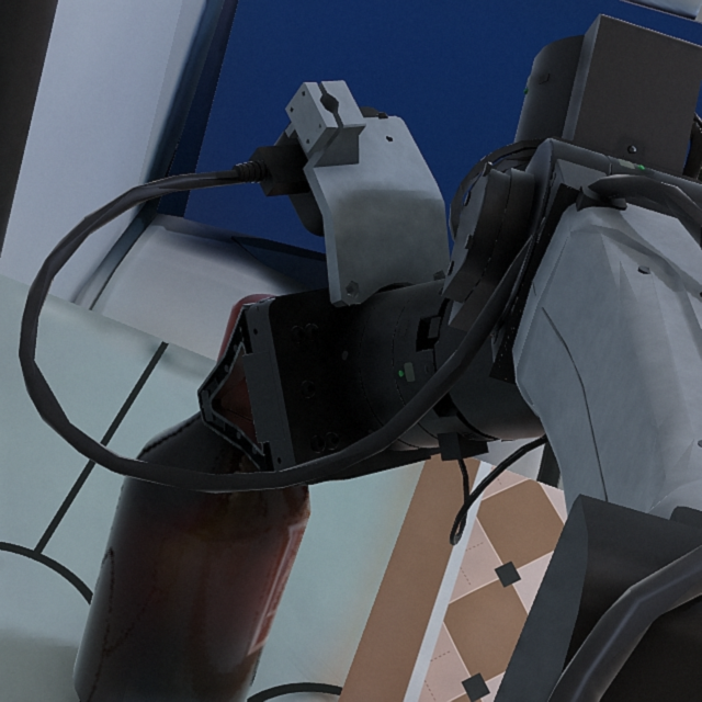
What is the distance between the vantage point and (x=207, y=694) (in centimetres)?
72.5

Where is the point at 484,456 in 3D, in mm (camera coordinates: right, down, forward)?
(113, 89, 1440)

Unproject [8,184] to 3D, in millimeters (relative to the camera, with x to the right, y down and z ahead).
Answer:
(-167, -81, 829)

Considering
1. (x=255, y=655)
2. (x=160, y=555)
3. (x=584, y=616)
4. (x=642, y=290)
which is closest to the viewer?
(x=584, y=616)

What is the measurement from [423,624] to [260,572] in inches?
7.93

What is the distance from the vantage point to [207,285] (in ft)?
4.941

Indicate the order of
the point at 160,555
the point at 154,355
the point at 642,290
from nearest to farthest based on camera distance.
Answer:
the point at 642,290 → the point at 160,555 → the point at 154,355

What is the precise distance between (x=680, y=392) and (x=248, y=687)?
0.455 m

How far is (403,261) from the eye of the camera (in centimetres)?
60.5

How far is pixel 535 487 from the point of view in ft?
3.192

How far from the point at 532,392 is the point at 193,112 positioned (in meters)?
1.170

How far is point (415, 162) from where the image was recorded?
0.624 meters

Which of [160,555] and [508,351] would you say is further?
[160,555]

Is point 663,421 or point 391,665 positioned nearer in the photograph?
point 663,421

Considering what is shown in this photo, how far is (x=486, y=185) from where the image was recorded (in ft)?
1.509

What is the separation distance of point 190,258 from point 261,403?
37.82 inches

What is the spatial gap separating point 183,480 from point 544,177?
130mm

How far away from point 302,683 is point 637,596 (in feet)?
2.030

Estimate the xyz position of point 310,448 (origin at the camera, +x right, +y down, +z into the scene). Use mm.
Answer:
(-14, 33, 582)

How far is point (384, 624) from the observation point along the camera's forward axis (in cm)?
86.6

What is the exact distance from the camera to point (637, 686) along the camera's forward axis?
24.3cm

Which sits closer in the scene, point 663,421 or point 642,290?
point 663,421

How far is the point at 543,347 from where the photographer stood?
419mm
